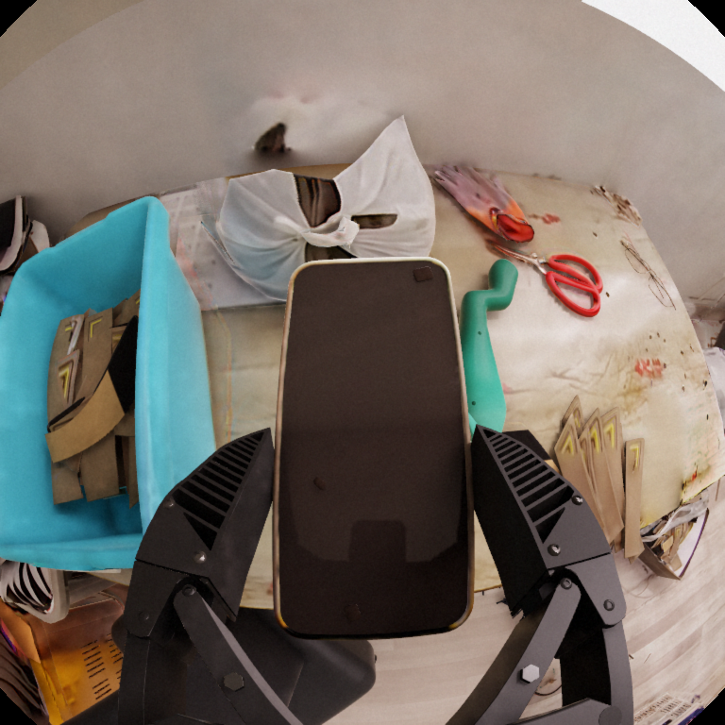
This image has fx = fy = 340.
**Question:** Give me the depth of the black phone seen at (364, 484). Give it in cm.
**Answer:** Roughly 11.6 centimeters from the viewpoint.

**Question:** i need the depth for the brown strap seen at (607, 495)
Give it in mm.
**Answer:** About 297 millimeters.

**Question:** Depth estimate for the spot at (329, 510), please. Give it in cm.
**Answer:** Depth: 11.3 centimeters.

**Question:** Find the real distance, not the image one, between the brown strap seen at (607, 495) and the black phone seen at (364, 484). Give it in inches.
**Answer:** Close to 13.9 inches.

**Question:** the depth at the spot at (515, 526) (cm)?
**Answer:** About 8.1 centimeters from the camera.

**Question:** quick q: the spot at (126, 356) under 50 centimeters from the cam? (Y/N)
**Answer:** Y

